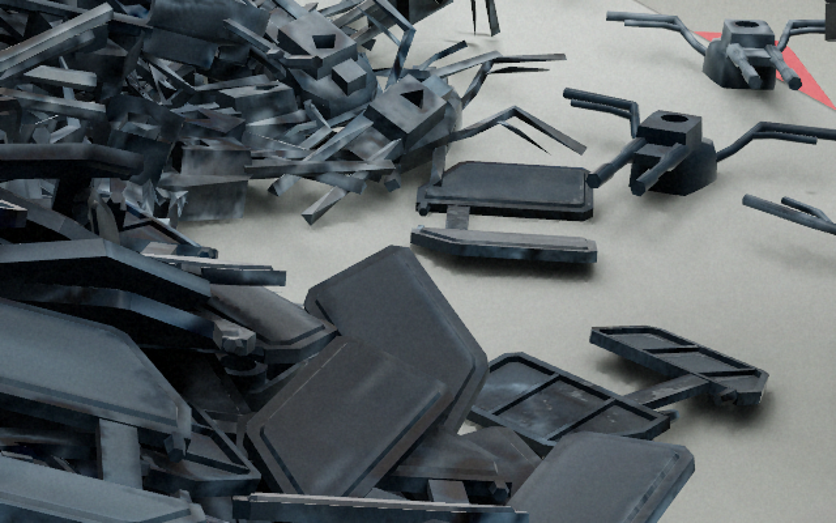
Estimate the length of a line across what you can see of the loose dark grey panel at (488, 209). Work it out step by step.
Physical size: about 4.4 cm
Endpoints: (415, 205), (592, 215)
Size in pixels = sqrt((592 - 415)^2 + (215 - 205)^2) = 177 px
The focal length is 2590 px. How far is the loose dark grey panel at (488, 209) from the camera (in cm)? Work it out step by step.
Distance from the camera = focal length * physical size / size in pixels = 2590 * 4.4 / 177 = 64.4 cm
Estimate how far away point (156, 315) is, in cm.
38.4
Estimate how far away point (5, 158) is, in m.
0.42
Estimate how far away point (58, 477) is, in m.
0.33
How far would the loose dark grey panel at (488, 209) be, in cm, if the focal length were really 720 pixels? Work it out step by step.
Distance from the camera = focal length * physical size / size in pixels = 720 * 4.4 / 177 = 17.9 cm
